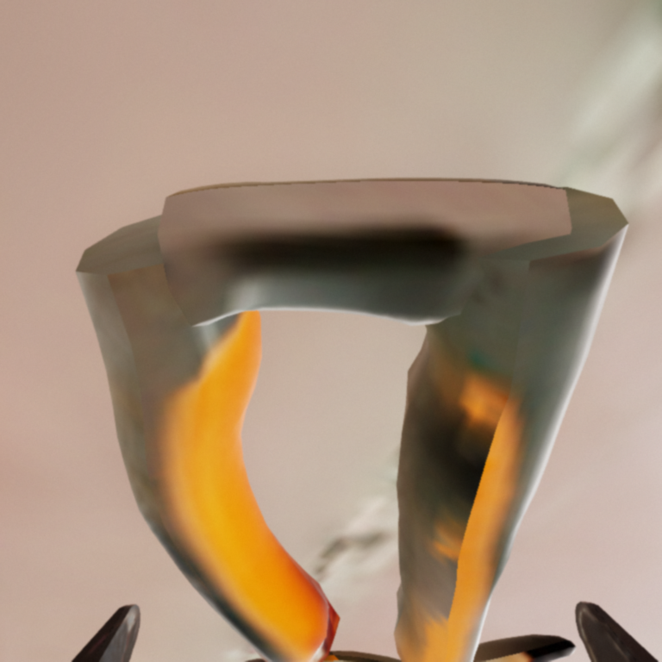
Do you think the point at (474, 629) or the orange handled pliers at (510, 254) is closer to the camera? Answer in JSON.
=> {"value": "orange handled pliers at (510, 254)"}
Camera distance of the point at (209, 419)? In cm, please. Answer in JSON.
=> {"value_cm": 6.1}
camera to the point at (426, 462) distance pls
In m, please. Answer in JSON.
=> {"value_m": 0.065}
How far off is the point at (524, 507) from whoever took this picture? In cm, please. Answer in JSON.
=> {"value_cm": 6.9}
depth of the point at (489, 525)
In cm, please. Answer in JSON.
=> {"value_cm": 6.8}
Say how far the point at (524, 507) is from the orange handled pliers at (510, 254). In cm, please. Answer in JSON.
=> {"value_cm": 4.6}
